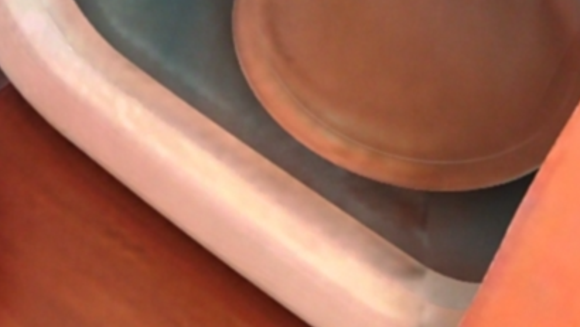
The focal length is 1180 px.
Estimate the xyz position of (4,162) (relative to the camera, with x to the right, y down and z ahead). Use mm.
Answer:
(-66, 0, 271)

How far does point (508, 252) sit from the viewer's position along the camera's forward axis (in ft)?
0.562

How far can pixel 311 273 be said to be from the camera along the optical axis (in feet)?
0.789

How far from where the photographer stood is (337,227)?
23.7cm

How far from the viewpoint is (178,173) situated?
0.818 feet

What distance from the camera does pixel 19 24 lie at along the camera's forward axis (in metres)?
0.256

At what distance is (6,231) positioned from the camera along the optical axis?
0.855ft

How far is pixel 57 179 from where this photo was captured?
0.270m

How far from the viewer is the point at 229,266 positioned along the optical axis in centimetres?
26.4

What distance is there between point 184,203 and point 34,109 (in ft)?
0.168

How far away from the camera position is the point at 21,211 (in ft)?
0.866

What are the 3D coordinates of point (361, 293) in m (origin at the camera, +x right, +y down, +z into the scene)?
(0.014, 0.026, 0.237)

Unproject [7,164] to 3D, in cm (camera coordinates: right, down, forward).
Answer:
(-6.5, 0.0, 27.1)
